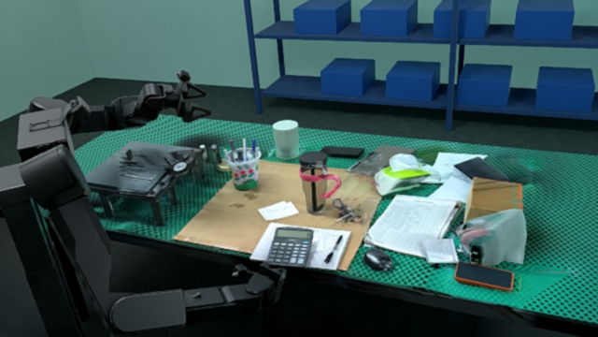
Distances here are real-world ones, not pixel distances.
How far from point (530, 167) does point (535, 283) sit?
2.228ft

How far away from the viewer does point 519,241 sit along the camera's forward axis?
1.539 m

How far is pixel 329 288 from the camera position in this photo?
103.58 inches

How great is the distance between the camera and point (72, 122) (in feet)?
5.338

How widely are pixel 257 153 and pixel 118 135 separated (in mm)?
940

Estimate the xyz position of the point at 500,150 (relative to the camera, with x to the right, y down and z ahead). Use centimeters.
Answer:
(79.9, -7.2, 214.0)

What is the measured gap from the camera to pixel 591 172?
193.3 cm

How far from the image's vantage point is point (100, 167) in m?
1.946

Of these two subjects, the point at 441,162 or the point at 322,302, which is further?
the point at 322,302

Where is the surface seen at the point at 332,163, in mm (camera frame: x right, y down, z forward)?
(132, -20, 2147)

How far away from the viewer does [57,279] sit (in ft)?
4.964

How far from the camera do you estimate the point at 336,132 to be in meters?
2.410

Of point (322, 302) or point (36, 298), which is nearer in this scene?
point (36, 298)

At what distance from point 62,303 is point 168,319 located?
49.2 cm

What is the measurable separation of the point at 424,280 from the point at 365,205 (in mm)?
421

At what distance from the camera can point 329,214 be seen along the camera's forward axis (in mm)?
1803

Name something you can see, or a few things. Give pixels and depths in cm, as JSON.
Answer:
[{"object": "light brown desk mat", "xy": [233, 232], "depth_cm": 175.1}, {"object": "raised platform", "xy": [143, 161], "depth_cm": 196.2}, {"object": "dark grey calculator", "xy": [292, 248], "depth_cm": 160.2}, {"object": "pouch", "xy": [493, 249], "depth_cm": 149.4}]

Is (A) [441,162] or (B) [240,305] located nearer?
(B) [240,305]
